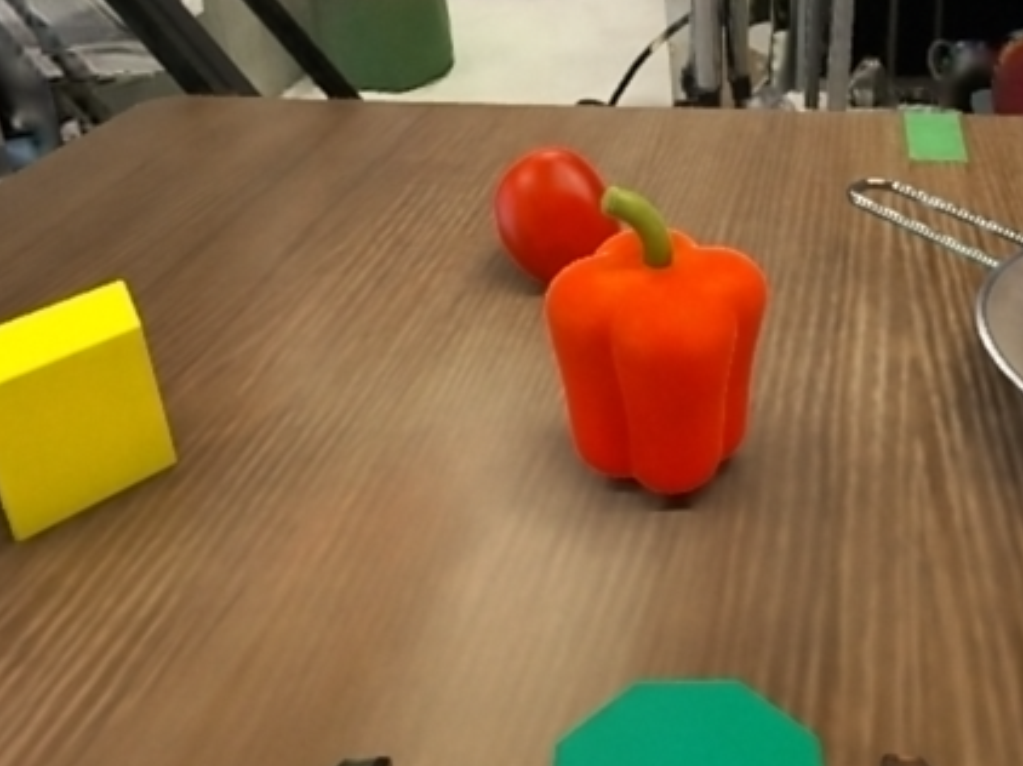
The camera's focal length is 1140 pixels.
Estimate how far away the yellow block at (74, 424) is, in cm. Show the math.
Real span ~ 4.7 cm
Edge pixels: (34, 315), (102, 498)
Apparent span = sqrt((102 - 34)**2 + (498 - 315)**2) = 195 px
Distance from the camera = focal length * real span / apparent span = 1140 * 4.7 / 195 = 27.5 cm
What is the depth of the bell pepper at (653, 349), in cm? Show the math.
Real span ~ 6.0 cm
Edge pixels: (588, 465), (712, 247)
Apparent span = sqrt((712 - 588)**2 + (465 - 247)**2) = 251 px
Distance from the camera = focal length * real span / apparent span = 1140 * 6.0 / 251 = 27.3 cm
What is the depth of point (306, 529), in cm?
26.3
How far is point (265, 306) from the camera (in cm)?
36.3
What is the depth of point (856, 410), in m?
0.30
